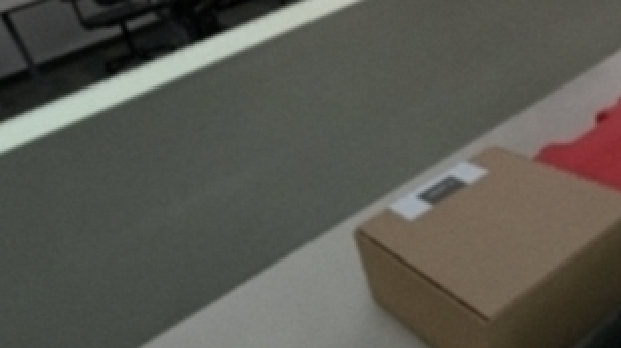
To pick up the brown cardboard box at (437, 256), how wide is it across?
26.1 centimetres
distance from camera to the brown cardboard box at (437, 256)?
60.5 centimetres
